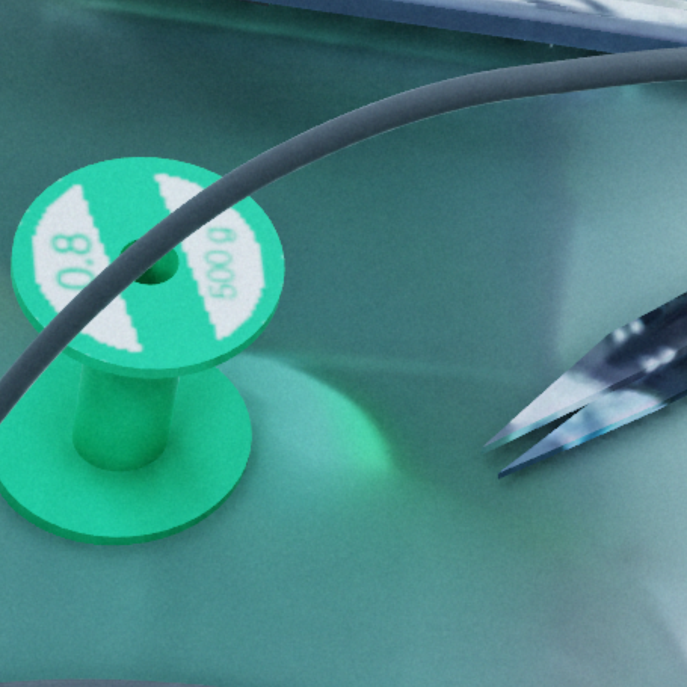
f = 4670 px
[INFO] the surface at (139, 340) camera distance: 101.3 cm
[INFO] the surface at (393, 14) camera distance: 115.8 cm
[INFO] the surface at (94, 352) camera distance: 100.9 cm
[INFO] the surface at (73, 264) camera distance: 102.3 cm
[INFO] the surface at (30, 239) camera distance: 102.5 cm
